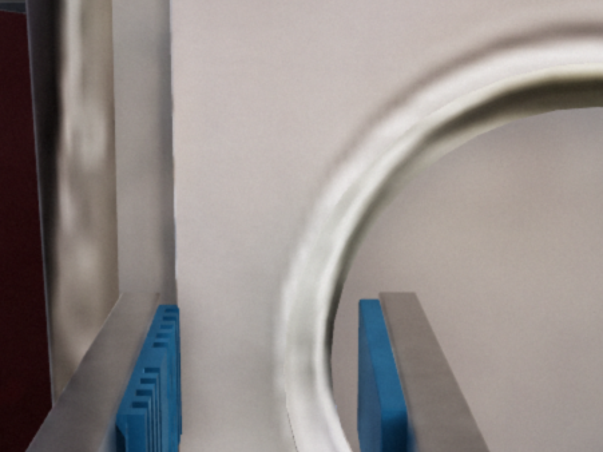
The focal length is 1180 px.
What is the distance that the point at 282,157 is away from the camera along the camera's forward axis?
17.1 cm

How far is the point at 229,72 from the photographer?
0.169 meters

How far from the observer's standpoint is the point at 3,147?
1.896ft

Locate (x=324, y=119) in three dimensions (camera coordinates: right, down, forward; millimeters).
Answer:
(3, -15, 170)

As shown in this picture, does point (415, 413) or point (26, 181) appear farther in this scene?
point (26, 181)

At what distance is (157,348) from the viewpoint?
0.518ft

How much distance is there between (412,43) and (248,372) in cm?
5.5

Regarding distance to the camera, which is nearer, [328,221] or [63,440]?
[63,440]

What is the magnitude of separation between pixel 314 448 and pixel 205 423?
0.058 ft

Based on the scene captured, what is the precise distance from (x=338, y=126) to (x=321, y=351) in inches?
1.38

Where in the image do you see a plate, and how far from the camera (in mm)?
[342,96], 170 mm

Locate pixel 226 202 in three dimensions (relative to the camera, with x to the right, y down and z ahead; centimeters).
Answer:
(-1.1, -0.3, 17.3)

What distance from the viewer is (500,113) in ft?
0.567

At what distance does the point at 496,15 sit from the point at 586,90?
0.018m

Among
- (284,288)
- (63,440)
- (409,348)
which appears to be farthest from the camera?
(284,288)

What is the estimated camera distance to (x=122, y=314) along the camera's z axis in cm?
16.8

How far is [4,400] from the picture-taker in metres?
0.607

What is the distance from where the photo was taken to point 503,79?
172 millimetres
